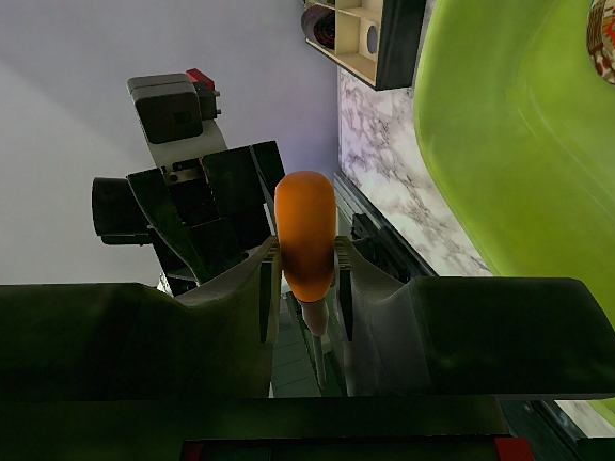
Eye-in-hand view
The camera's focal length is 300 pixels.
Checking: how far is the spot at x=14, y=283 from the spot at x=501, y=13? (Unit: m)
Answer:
1.081
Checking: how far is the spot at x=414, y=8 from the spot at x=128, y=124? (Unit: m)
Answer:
0.576
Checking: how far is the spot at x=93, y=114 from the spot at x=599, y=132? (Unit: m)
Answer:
0.761
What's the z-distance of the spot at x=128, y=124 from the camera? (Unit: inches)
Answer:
24.7
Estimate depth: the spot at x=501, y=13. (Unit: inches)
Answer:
7.7
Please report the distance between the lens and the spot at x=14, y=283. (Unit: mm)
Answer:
779
